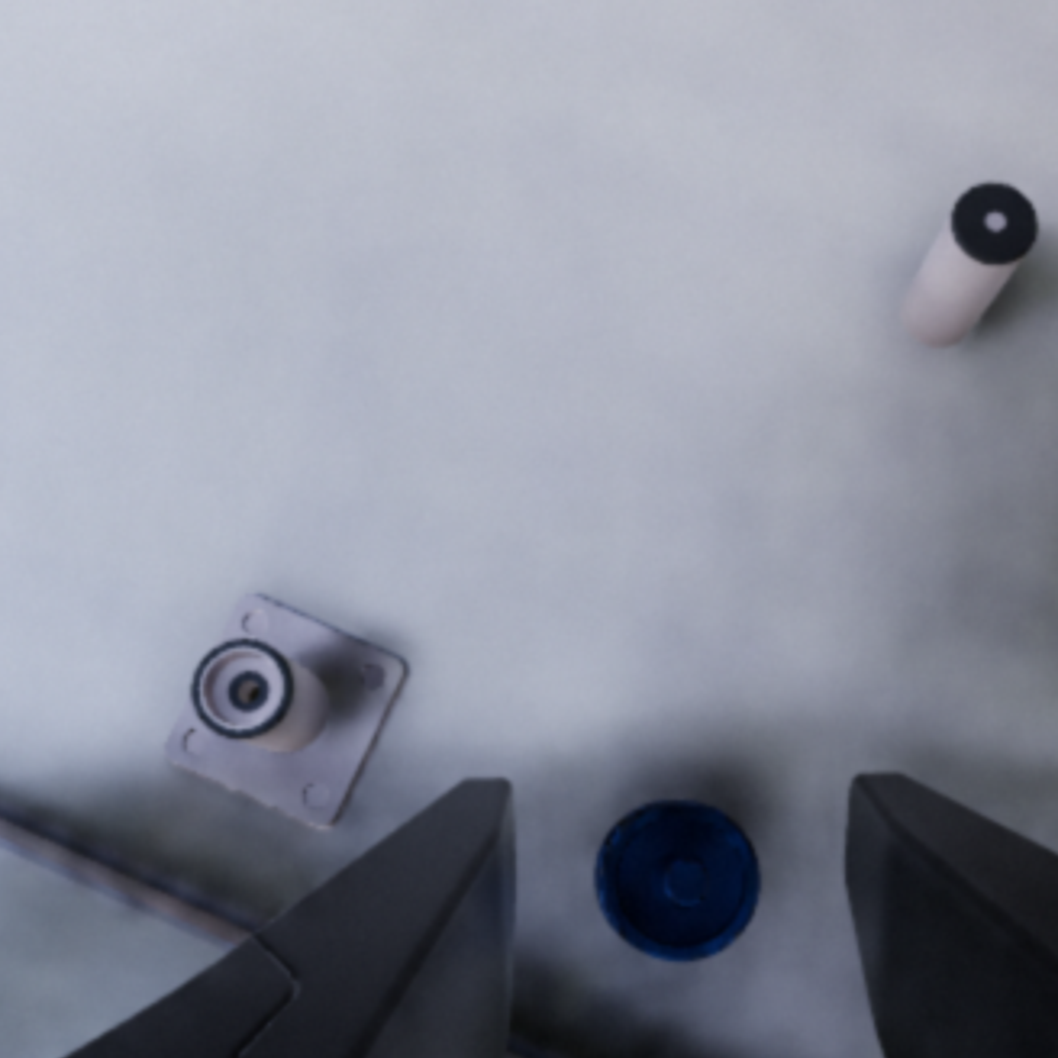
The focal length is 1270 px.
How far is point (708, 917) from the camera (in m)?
0.107
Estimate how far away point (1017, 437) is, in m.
0.129
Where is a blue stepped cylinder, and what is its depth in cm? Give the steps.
Location: (695, 911)
Endpoints: (593, 880), (760, 880)
Span in pixels = 760 - 593 = 167 px
True span ~ 1.4 cm
Depth = focal length * true span / span in pixels = 1270 * 1.4 / 167 = 10.6 cm
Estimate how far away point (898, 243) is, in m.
0.132
